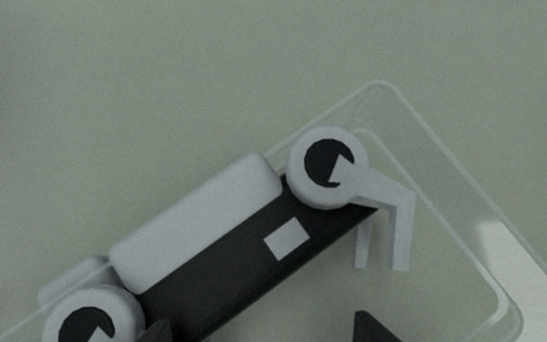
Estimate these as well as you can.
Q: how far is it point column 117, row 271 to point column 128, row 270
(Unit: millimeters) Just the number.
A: 5
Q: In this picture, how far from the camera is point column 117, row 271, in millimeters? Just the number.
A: 117
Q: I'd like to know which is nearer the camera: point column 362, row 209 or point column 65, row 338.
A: point column 65, row 338
